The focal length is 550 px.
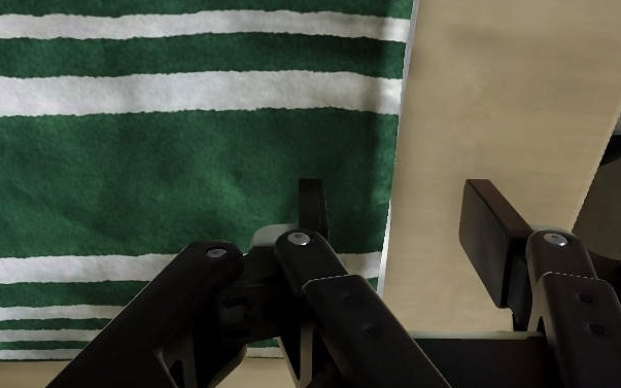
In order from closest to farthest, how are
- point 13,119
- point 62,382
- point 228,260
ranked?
point 62,382 < point 228,260 < point 13,119

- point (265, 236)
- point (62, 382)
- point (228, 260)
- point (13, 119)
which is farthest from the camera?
point (13, 119)

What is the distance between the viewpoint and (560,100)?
7.04 inches

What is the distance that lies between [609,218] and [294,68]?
819mm

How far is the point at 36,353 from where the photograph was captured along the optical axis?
223mm

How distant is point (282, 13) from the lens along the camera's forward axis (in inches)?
6.12

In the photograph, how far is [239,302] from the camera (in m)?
0.117

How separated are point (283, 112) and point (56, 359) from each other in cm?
14.6

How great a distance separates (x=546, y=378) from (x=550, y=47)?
115 millimetres

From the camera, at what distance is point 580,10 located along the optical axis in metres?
0.165

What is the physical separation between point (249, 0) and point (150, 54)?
1.33 inches

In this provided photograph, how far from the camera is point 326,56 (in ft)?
0.531

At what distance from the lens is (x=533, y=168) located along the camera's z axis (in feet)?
0.628

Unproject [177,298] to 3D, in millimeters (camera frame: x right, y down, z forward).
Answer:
(-25, 19, 101)

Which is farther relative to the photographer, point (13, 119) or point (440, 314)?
point (440, 314)

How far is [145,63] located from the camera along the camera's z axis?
6.37 inches

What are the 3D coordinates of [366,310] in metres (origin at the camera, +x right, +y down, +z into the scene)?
(0.009, 0.019, 0.092)

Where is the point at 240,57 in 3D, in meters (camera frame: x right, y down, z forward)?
(-0.021, -0.041, 0.162)

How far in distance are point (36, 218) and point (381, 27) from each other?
134 millimetres

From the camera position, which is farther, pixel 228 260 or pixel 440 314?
pixel 440 314

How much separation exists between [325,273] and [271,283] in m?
0.014

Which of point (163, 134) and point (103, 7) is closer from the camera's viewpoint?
point (103, 7)

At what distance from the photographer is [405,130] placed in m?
0.183
